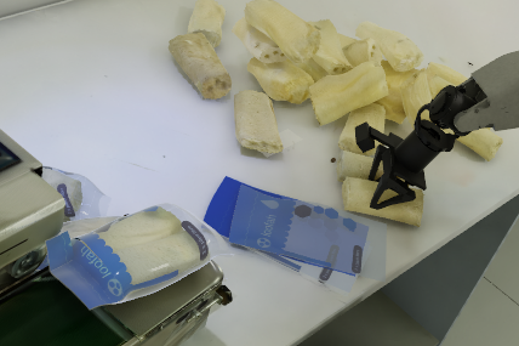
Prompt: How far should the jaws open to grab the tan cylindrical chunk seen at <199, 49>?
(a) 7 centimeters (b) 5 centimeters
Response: a

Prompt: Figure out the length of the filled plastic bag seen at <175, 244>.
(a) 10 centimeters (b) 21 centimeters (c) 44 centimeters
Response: b

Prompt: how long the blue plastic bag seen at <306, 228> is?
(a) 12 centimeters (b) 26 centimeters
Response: b

